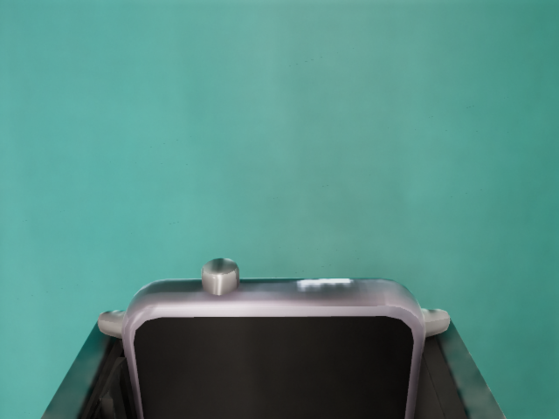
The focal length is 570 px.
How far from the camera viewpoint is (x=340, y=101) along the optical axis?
16.5 centimetres

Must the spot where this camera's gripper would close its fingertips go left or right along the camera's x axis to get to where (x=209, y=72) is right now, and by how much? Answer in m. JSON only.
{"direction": "left", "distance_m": 0.020}

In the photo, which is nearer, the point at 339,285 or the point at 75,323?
the point at 339,285

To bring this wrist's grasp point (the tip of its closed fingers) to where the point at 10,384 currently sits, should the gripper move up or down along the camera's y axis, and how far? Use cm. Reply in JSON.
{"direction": "down", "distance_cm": 3.2}

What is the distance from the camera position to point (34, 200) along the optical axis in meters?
0.180

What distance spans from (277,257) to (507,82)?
0.084m

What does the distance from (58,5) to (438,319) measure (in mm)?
141

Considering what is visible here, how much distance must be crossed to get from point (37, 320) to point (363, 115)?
125 millimetres

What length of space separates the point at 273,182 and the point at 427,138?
4.7 cm

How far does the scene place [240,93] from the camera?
0.167 metres

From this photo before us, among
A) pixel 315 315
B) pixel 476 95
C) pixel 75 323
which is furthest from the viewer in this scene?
pixel 75 323

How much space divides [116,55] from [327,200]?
7.6 cm

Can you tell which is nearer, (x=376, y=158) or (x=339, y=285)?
(x=339, y=285)

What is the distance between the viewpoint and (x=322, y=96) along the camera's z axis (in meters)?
0.165

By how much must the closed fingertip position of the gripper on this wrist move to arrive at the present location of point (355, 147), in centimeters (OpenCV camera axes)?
(2.3, -4.6, 6.5)

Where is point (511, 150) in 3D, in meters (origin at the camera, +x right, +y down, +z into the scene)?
(0.067, -0.017, 0.164)

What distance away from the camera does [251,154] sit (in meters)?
0.171

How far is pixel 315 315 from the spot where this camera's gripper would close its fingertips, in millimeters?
21

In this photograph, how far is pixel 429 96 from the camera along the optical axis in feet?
0.533

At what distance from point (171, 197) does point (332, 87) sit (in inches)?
2.33

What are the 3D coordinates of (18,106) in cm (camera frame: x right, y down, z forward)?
(-8.0, -3.2, 17.4)

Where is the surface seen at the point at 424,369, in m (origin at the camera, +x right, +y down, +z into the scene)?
(0.023, 0.025, 0.089)

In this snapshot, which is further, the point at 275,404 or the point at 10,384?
the point at 10,384

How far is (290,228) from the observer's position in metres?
0.174

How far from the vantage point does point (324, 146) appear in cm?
16.8

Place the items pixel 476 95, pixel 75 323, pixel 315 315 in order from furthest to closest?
pixel 75 323 > pixel 476 95 > pixel 315 315

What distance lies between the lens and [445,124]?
164 millimetres
